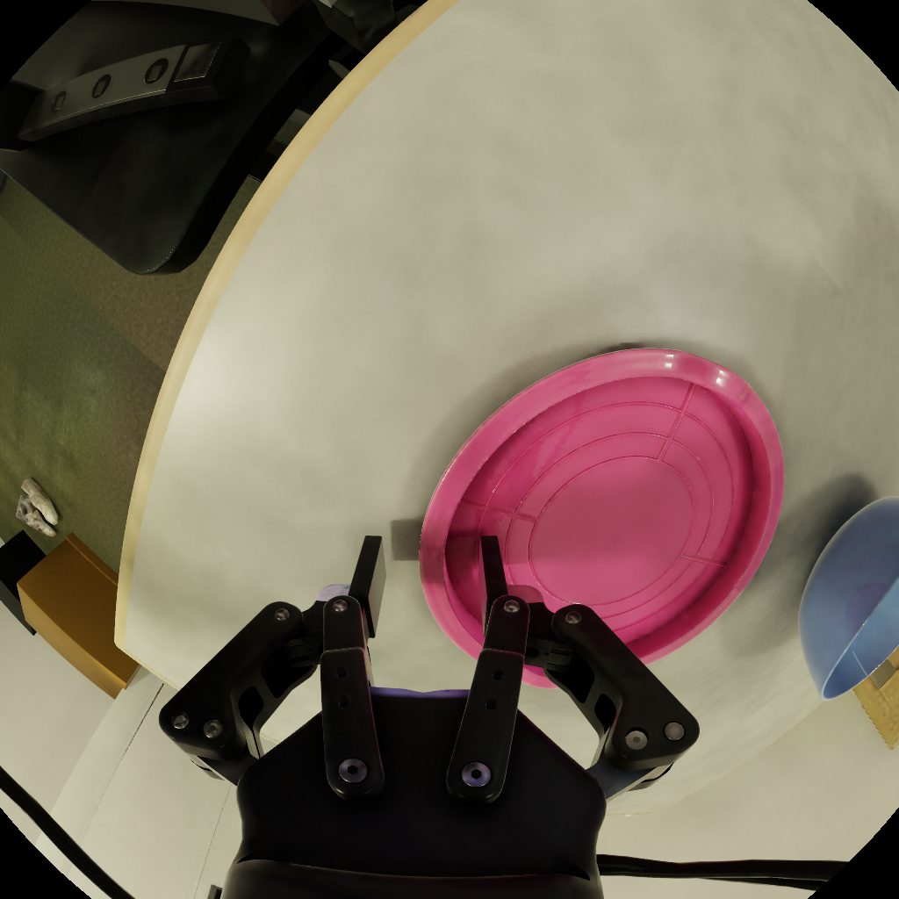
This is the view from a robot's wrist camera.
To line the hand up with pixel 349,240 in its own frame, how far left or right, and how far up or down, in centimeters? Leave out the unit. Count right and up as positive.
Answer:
-3, 12
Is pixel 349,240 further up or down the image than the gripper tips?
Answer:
up
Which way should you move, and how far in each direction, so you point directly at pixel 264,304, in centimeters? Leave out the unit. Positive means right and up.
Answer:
-6, 10
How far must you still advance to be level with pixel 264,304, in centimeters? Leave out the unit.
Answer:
1
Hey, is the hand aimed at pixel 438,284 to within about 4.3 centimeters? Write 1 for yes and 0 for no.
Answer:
0
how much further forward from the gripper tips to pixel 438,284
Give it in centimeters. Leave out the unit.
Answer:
1
